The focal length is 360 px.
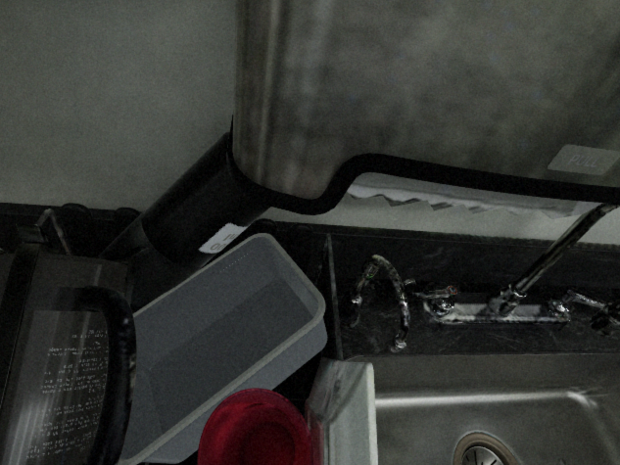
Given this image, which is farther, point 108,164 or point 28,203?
point 28,203

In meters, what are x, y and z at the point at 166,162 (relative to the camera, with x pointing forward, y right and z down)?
(0.408, -0.157, -0.079)

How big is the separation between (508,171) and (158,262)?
0.931 feet

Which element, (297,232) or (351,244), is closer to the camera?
(297,232)

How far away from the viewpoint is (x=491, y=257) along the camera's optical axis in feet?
1.823

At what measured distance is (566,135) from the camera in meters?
0.150

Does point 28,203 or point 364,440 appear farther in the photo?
point 28,203

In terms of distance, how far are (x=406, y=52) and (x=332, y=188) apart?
69mm

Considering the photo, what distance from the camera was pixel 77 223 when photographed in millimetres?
379

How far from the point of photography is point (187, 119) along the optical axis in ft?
1.215

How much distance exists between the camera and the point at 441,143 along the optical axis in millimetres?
154

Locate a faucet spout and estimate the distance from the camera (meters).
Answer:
(618, 321), 0.316 meters

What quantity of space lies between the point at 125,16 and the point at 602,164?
35.0 centimetres

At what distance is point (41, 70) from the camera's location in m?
0.328

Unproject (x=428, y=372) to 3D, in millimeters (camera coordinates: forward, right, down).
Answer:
(572, 187, 218)

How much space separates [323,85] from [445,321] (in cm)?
46.5

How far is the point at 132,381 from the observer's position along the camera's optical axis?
219 mm

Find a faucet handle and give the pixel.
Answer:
(408, 286)

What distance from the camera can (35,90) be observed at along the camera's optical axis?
0.341 metres
